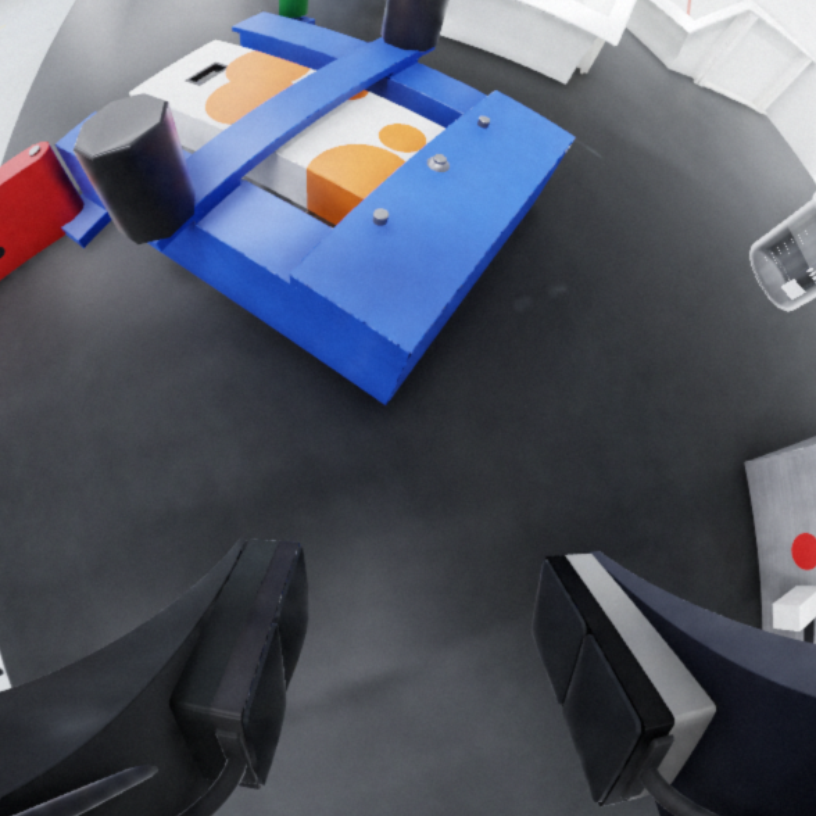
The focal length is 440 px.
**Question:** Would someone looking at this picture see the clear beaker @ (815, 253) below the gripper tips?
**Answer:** no

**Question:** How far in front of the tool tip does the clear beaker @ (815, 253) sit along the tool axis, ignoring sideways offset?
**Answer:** about 9.3 cm

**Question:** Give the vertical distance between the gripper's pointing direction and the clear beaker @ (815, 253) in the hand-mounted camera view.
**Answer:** 10.9 cm up

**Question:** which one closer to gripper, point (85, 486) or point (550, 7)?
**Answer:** point (85, 486)

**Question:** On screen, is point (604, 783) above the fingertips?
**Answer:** no

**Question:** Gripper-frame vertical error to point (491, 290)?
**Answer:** 6.4 cm up

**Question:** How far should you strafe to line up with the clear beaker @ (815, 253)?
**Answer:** 22.7 cm to the right

